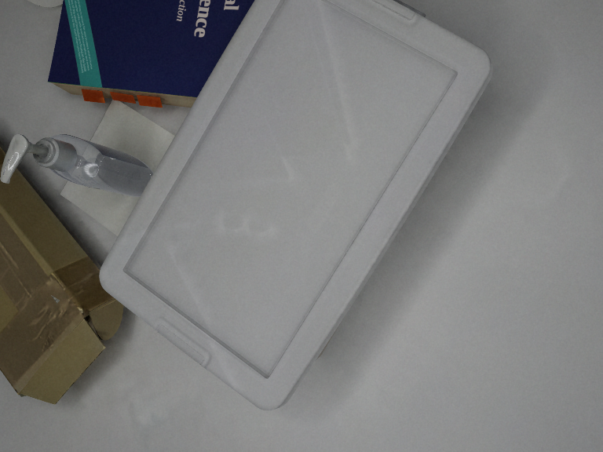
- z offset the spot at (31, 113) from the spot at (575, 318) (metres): 0.19
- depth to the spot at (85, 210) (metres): 0.84
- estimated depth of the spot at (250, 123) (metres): 0.66
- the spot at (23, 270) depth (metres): 0.79
